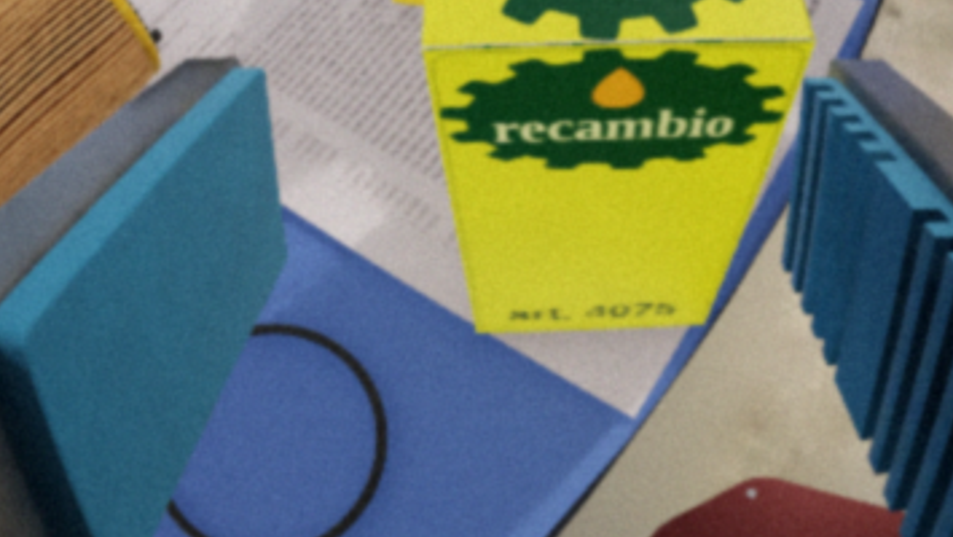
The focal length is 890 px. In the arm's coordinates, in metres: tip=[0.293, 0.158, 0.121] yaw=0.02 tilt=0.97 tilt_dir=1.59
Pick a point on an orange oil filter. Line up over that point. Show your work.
Orange oil filter: pixel (30, 76)
Spot straight below the gripper: (543, 510)
Error right in the picture ≈ -0.176 m
Error up in the picture ≈ 0.121 m
Picture right, in the arm's axes = (cos(yaw), sin(yaw)) = (cos(0.02), sin(0.02)) = (1.000, 0.020)
Picture up, in the arm's axes = (-sin(yaw), cos(yaw)) = (-0.020, 1.000)
Move = error right * picture right + error up * picture up = -0.176 * (1.000, 0.020) + 0.121 * (-0.020, 1.000) = (-0.178, 0.117) m
Goal = tip + move = (0.293, 0.158) + (-0.178, 0.117) = (0.115, 0.275) m
Length of the move = sqrt((-0.178)^2 + 0.117^2) = 0.213 m
Already lined up (within 0.02 m)? 0.213 >= 0.02, so no
